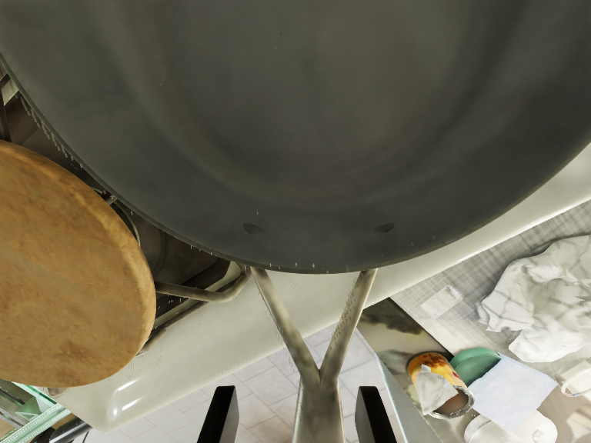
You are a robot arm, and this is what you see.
[request] Compute the depth of the grate near 175,289 in camera coordinates.
[reply] approximately 143 millimetres
[request] Compute the depth of the green plastic lid near 482,362 in camera coordinates.
[reply] approximately 396 millimetres
[request] Compute the depth of the open tin near 428,380 in camera coordinates.
[reply] approximately 370 millimetres
[request] Compute the depth of the towel near 559,298 in camera coordinates.
[reply] approximately 317 millimetres
[request] Compute the depth of the surface at 392,235 in camera coordinates.
[reply] approximately 90 millimetres
[request] Compute the depth of the surface at 194,214 in camera coordinates.
[reply] approximately 89 millimetres
